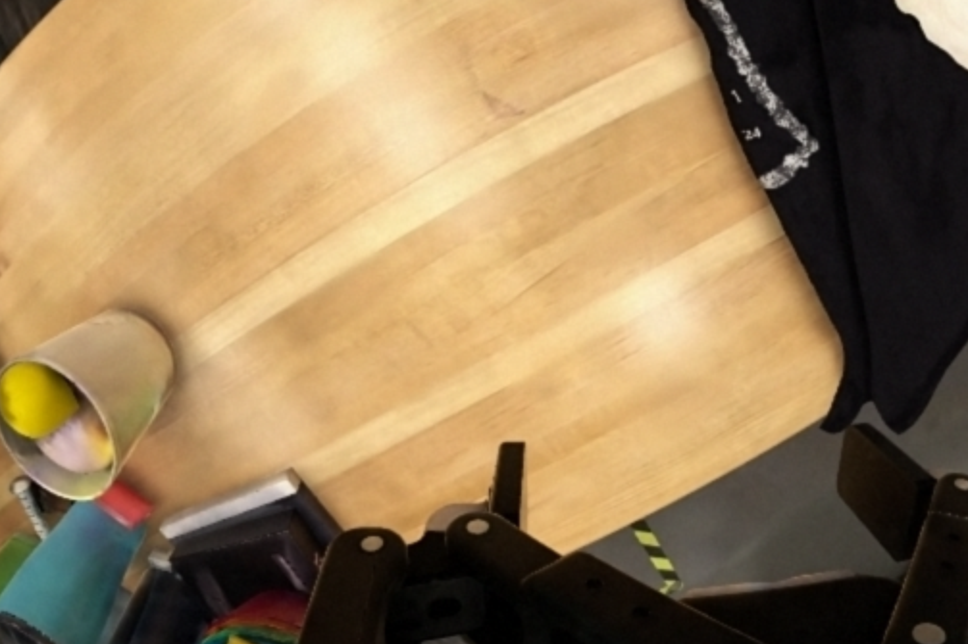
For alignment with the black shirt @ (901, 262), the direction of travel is right.
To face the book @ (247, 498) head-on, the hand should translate 10.8 in left and 6.5 in down.
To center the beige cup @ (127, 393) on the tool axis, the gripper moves 11.7 in left and 1.8 in down.
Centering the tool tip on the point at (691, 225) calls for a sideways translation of 2.4 in right.
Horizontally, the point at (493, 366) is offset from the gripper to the left.
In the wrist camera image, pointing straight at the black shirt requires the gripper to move up.
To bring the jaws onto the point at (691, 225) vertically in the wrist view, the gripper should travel 1.6 in up.
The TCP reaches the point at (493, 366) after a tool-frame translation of 3.0 in left, 2.3 in down and 10.2 in forward.
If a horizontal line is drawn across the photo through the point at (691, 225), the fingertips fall below it.
